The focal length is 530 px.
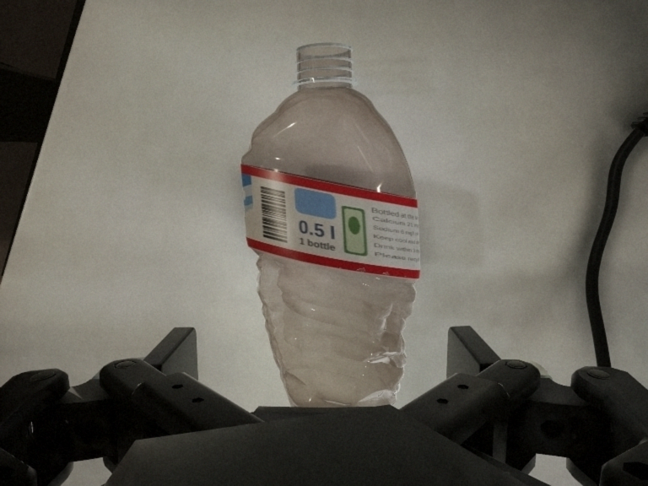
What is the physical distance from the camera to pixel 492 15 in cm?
26.1

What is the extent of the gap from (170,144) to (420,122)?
12.9 centimetres

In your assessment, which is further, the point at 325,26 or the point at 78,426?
the point at 325,26

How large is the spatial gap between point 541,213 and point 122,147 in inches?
8.66

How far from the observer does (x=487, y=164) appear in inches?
10.71

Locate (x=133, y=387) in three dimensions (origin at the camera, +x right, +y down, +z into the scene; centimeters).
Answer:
(-4.4, 3.3, 12.1)

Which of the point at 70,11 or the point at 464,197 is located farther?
the point at 70,11

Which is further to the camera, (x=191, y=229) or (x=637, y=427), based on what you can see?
(x=191, y=229)

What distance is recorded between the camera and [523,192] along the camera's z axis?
27.4 cm

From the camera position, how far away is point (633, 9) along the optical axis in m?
0.260

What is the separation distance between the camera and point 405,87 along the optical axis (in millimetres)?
266

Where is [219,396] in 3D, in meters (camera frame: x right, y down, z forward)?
(-0.021, 0.031, 0.107)

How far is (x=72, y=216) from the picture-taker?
0.278 metres

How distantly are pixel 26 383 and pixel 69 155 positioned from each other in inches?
7.02

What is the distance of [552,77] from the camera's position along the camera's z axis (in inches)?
10.44

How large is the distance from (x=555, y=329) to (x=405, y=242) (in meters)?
0.112

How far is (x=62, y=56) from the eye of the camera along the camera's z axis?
88.7 centimetres
